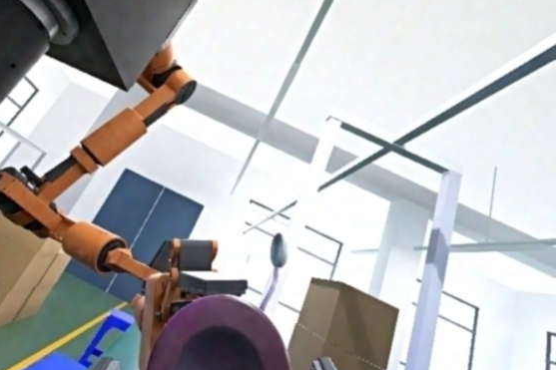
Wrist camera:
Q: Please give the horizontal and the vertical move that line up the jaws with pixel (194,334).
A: left: 1.0 centimetres / up: 0.9 centimetres
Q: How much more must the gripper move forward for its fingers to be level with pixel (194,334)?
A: 0.8 centimetres
